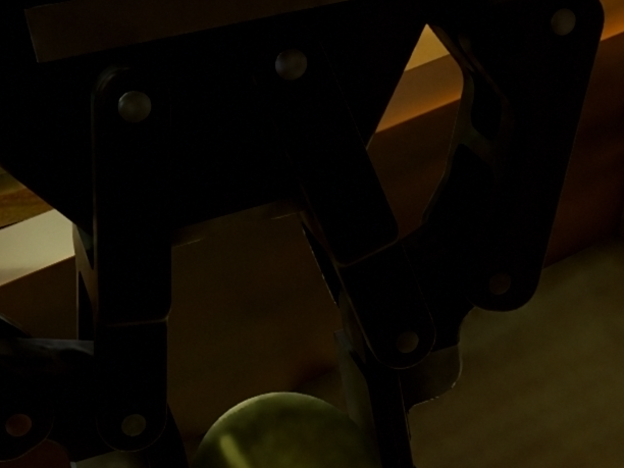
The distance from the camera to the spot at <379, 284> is 25.9 centimeters.
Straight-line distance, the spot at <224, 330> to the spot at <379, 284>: 16.4 centimeters.
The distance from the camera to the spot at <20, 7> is 22.8 centimeters.
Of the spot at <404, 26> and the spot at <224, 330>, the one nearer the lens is the spot at <404, 26>.
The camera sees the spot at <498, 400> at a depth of 45.0 centimeters.
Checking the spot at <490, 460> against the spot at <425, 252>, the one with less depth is the spot at <425, 252>.
